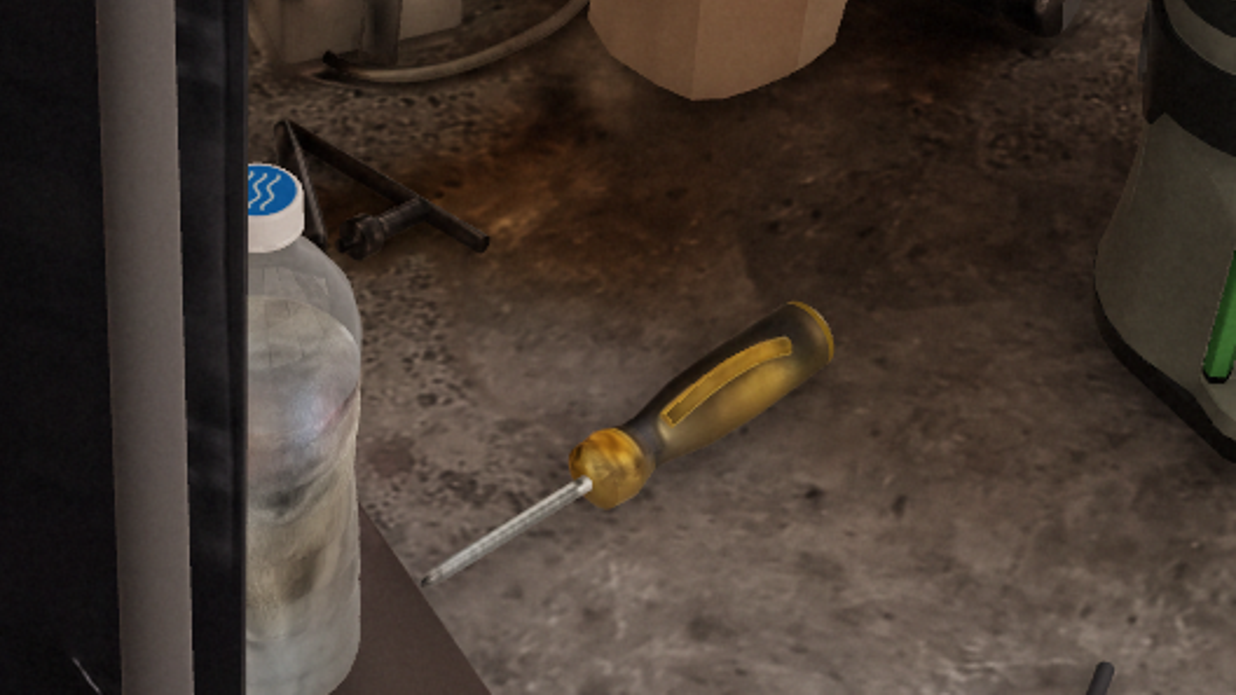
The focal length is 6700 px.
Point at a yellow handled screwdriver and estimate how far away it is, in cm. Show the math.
Location: (722, 398)
Opposite edges: (605, 428), (643, 485)
Span in the image = √((643 − 605)² + (485 − 428)²) = 69 px
True span ≈ 2.6 cm
Depth = focal length × true span ÷ span in the image = 6700 × 2.6 ÷ 69 = 252.5 cm
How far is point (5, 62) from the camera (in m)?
1.839
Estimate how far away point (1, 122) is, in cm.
185.4
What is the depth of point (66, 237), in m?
1.870
